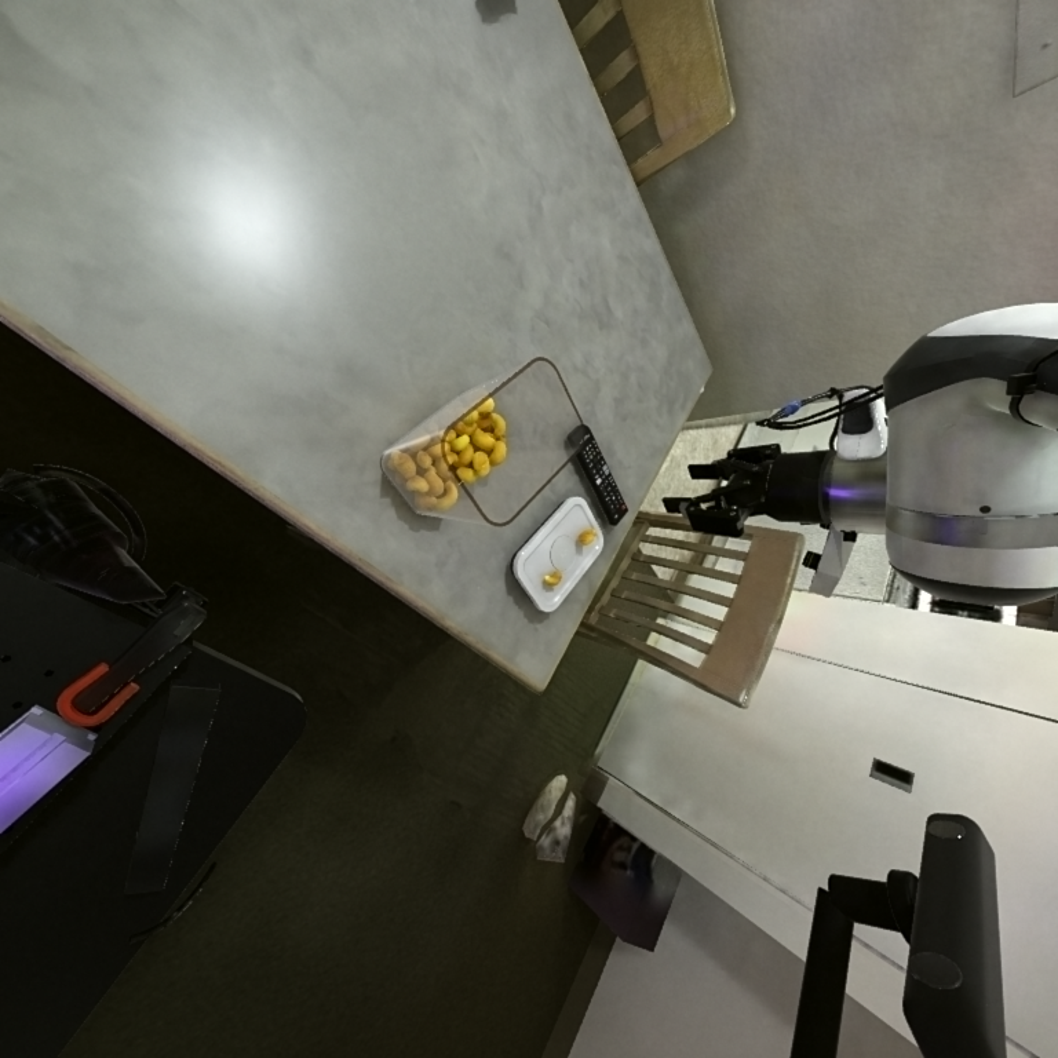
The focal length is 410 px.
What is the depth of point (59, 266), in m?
0.294
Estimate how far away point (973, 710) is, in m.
1.332
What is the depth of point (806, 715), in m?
1.573
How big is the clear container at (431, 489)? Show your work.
Real size ~ 20.4 cm
Edges: (414, 511), (570, 394)
Size in the image = sqrt((570 - 414)**2 + (511 - 394)**2) = 195 px
